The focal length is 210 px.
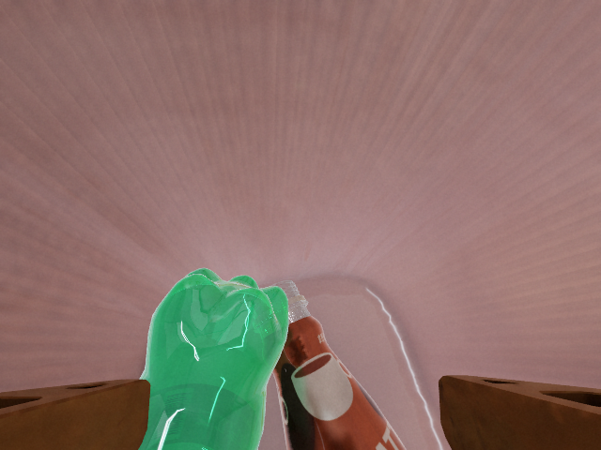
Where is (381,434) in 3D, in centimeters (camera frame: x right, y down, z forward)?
(3.8, 9.9, 10.0)

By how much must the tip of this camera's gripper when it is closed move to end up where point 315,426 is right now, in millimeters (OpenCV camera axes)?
(8, 48, 43)

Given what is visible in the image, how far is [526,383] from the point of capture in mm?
44

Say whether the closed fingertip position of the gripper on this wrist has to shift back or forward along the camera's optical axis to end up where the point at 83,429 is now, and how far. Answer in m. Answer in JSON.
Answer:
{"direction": "back", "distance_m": 0.017}

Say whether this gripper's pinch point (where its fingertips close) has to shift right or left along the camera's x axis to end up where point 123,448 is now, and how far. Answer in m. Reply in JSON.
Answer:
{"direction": "left", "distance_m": 0.039}

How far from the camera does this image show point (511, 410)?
37mm

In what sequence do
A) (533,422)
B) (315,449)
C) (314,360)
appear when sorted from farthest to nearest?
(314,360) → (315,449) → (533,422)

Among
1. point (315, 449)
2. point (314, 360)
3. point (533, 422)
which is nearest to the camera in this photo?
point (533, 422)

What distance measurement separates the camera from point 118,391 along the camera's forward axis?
47 mm

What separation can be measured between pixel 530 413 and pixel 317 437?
3.77 inches

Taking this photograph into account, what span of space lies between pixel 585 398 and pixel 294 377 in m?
0.106

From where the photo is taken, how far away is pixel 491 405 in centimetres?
4.1

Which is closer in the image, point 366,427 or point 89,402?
point 89,402

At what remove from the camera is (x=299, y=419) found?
0.104 metres

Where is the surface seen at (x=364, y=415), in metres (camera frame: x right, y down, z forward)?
(0.031, 0.093, 0.103)

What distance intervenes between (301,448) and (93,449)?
92mm

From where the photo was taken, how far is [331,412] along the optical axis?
0.332ft

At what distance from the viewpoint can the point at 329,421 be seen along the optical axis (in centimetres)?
9.9

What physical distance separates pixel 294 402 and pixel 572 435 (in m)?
0.108

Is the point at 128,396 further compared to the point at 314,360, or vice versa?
the point at 314,360

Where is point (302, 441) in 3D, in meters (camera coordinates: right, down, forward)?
(0.001, 0.101, 0.099)

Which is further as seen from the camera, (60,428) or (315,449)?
(315,449)

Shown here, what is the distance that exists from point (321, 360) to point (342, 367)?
1.5cm

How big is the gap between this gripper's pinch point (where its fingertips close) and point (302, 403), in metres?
0.065

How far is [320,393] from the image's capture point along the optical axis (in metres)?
0.107

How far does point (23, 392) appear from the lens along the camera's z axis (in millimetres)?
41

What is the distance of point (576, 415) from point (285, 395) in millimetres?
115
